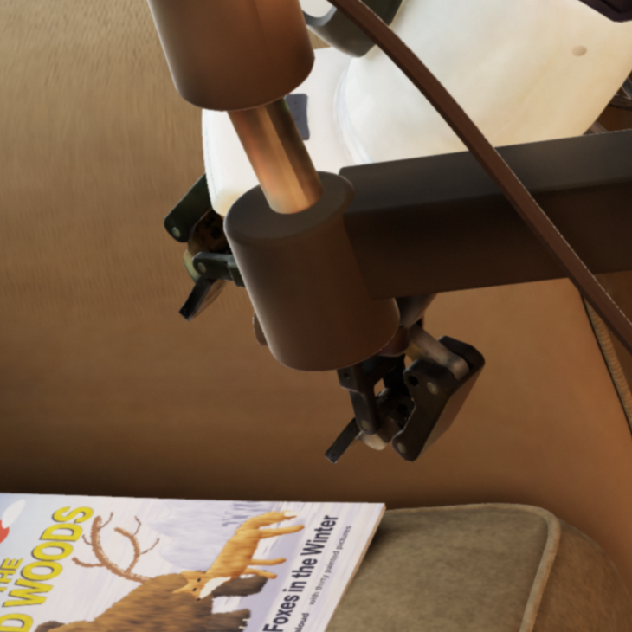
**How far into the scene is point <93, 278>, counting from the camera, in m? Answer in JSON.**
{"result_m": 1.32}

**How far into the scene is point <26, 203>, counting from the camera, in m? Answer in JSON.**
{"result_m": 1.31}

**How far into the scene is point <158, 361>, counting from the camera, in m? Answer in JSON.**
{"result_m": 1.33}

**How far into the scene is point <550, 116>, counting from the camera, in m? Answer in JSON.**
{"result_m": 0.91}

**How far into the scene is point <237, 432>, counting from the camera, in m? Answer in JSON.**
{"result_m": 1.35}

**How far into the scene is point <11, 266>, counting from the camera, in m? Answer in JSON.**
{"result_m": 1.33}

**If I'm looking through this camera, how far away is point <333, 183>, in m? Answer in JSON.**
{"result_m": 0.55}

